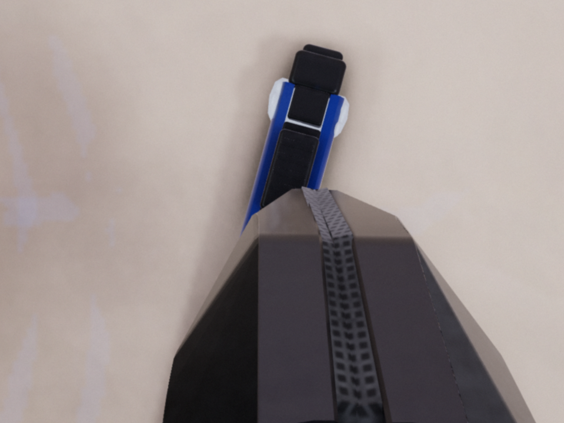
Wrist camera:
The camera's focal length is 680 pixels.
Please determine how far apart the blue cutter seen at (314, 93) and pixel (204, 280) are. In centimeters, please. They're about 4.7 cm apart.
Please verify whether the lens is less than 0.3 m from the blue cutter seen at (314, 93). Yes.
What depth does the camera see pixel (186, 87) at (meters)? About 0.151 m from the camera.
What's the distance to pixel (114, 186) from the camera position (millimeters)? Pixel (114, 186) sits about 150 mm away.
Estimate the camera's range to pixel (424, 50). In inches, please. Roughly 6.0 in.
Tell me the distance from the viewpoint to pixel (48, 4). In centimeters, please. Pixel (48, 4) sits about 15.2 cm away.
